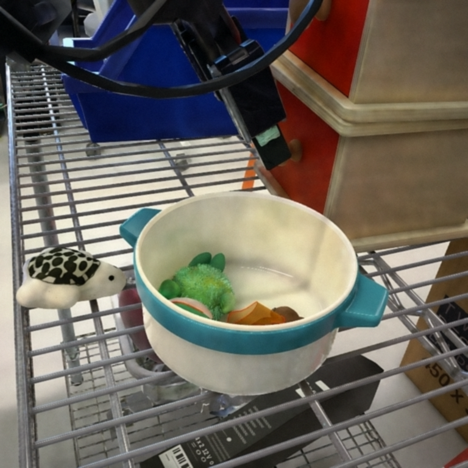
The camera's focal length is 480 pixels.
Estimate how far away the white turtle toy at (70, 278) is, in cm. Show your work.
Actual size ≈ 6.3 cm
Opposite edges: (23, 277), (126, 280)
Size in the image = √((126 − 23)² + (280 − 277)²) = 103 px
Distance from the camera = focal length × actual size ÷ size in the image = 480 × 6.3 ÷ 103 = 29.4 cm
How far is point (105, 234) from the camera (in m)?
1.565
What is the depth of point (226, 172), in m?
0.475
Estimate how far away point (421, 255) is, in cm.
160.6
